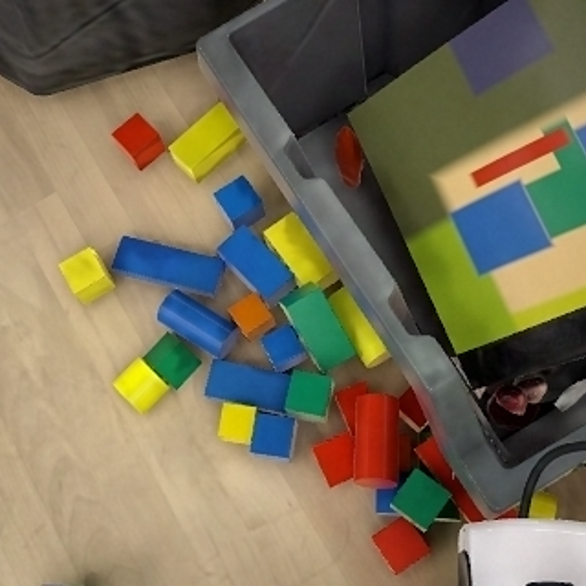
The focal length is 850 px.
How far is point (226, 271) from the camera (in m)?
0.689
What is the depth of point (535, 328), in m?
0.494
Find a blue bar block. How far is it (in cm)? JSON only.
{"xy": [266, 271], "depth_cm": 65.3}
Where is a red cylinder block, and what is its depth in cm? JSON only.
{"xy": [370, 440], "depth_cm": 57.7}
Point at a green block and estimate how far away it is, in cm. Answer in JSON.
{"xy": [182, 361], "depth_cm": 65.9}
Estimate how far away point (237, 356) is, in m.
0.666
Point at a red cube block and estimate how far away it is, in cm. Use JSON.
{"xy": [411, 546], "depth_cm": 57.9}
